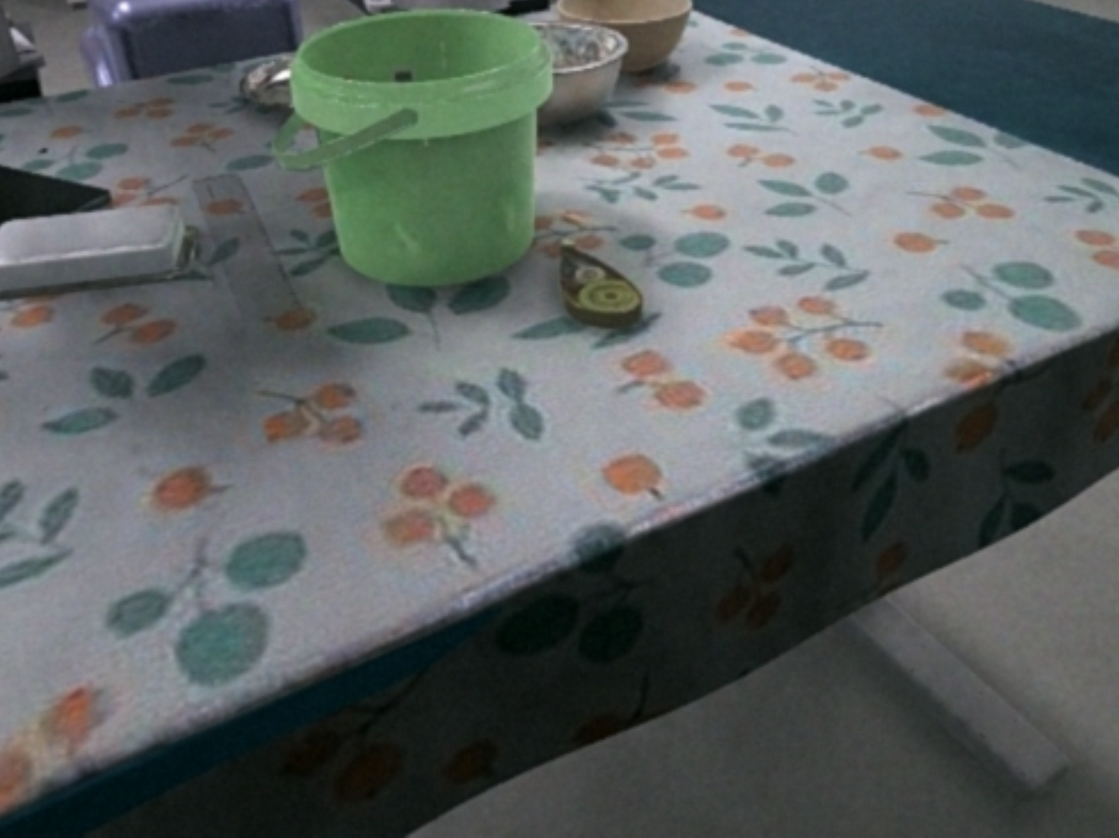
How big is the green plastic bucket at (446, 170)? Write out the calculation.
Real size: about 15.2 cm
Edges: (281, 128), (534, 159)
Size in pixels = sqrt((534 - 281)^2 + (159 - 128)^2) = 255 px
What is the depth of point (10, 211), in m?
0.641
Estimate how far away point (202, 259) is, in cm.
59.2
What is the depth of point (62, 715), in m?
0.326
